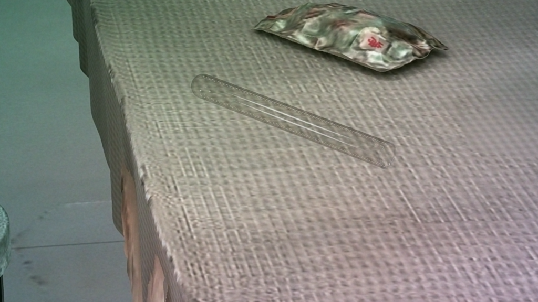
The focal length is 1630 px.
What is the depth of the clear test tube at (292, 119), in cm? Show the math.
Real span ≈ 2.0 cm
Edge pixels: (288, 132), (297, 108)
Apparent span = √((297 - 288)² + (132 - 108)²) = 26 px
Depth = focal length × real span / apparent span = 1630 × 2.0 / 26 = 125.4 cm
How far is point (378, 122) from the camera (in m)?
1.281
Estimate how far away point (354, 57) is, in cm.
138.1
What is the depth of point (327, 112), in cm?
129.8
